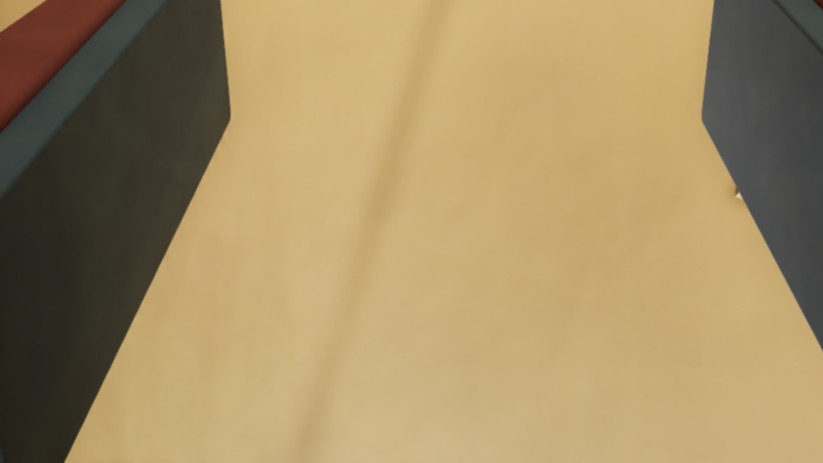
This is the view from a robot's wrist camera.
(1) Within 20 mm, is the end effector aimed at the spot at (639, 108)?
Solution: Nope
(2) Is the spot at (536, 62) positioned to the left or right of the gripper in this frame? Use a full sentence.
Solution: The lateral correction needed for the spot at (536, 62) is to the right.
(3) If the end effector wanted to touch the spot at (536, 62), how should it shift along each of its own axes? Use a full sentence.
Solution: The fingertips will meet the spot at (536, 62) after a gripper-frame move of 11 mm to the right, 20 mm down and 42 mm forward.
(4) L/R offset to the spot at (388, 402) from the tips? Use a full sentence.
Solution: The lateral offset of the spot at (388, 402) from the gripper fingertips is 11 mm to the left.
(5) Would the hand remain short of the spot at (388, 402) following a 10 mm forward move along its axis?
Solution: Yep
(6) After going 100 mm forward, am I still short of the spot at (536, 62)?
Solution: Nope
